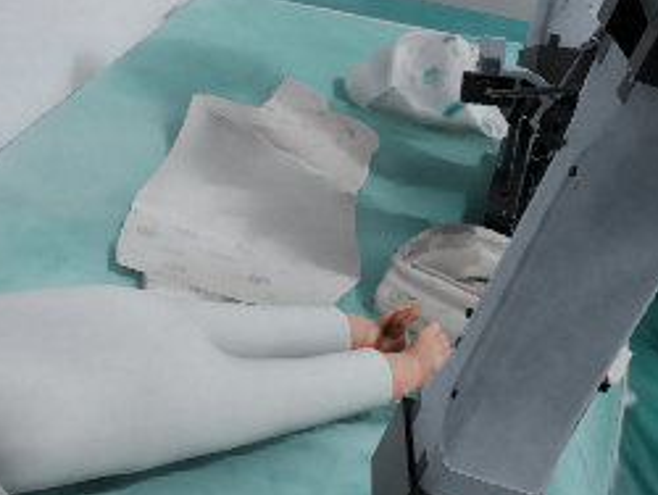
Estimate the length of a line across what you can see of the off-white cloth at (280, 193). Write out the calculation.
Physical size ~ 19.8 cm
Edge pixels: (150, 176), (357, 204)
Apparent size = sqrt((357 - 150)**2 + (204 - 176)**2) = 209 px
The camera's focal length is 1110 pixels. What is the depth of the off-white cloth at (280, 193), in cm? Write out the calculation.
Distance from the camera = focal length * physical size / apparent size = 1110 * 19.8 / 209 = 105.2 cm
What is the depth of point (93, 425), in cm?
62.4
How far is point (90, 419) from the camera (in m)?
0.624
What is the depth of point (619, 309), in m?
0.426
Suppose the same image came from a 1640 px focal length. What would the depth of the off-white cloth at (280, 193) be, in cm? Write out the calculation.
Distance from the camera = focal length * physical size / apparent size = 1640 * 19.8 / 209 = 155.4 cm
